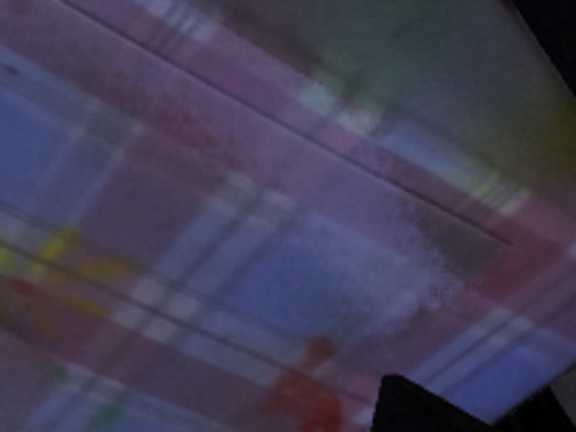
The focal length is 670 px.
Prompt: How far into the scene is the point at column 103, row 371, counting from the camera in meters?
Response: 0.238 metres

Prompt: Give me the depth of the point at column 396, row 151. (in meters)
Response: 0.198 metres

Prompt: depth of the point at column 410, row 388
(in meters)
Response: 0.111 metres

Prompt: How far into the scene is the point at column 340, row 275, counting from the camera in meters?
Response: 0.225 metres

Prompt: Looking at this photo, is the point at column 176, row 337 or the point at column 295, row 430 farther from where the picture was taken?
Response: The point at column 295, row 430

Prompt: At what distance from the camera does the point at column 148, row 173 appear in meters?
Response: 0.184 metres

